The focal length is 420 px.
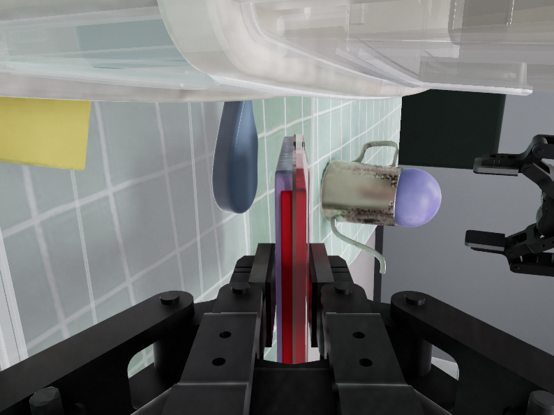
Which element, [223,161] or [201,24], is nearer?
[201,24]

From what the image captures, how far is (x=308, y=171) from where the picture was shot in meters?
0.132

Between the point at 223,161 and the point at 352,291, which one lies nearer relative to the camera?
the point at 352,291

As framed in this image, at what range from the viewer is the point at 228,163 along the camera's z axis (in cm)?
23.5

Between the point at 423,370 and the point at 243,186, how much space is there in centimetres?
16.1

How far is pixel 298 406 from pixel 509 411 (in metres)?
0.042

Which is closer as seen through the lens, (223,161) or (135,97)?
(135,97)

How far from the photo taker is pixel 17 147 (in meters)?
0.105

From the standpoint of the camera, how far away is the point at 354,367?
0.075m

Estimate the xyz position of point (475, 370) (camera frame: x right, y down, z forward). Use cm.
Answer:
(4.2, 3.5, 8.8)

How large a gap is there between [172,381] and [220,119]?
163mm

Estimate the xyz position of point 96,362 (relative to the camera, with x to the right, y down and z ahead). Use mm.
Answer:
(-38, 32, 87)

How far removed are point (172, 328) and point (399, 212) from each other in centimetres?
35.8

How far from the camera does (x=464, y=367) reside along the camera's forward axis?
9.1cm

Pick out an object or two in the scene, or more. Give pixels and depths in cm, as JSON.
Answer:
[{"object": "metal pitcher", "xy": [347, 184], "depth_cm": 44.4}, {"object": "purple ball", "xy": [421, 187], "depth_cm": 41.9}]

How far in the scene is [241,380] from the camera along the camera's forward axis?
0.236 feet

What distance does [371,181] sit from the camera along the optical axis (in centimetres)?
43.7

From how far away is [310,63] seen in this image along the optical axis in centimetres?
6.1
